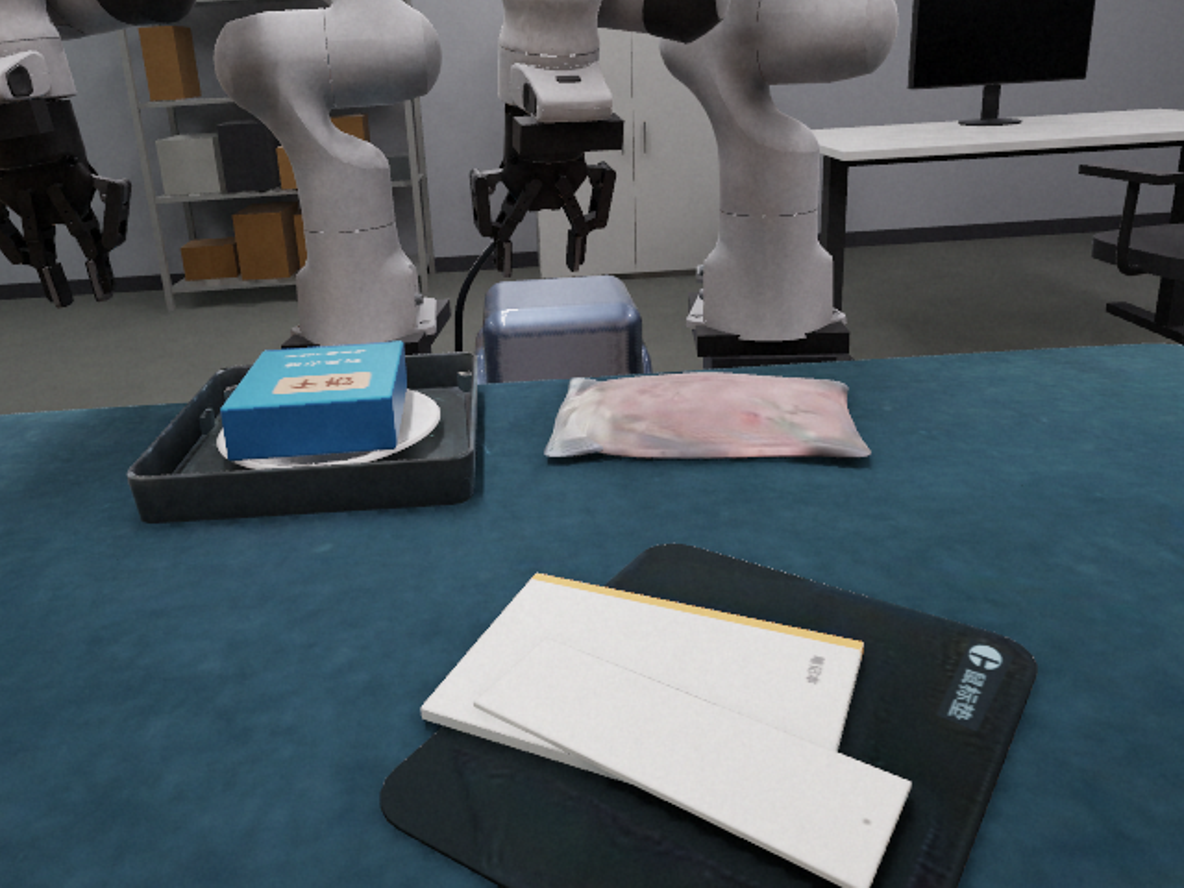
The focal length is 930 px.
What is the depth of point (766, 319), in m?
1.056
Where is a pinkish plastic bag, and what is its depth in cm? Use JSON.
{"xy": [785, 409], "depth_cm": 84.7}
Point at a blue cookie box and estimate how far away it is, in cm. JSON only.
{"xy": [365, 402], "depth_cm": 79.5}
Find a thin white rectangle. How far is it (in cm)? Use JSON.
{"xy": [554, 705], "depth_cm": 49.6}
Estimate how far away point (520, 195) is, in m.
0.858
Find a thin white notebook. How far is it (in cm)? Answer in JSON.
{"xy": [720, 661], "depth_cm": 53.0}
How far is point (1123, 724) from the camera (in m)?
0.479
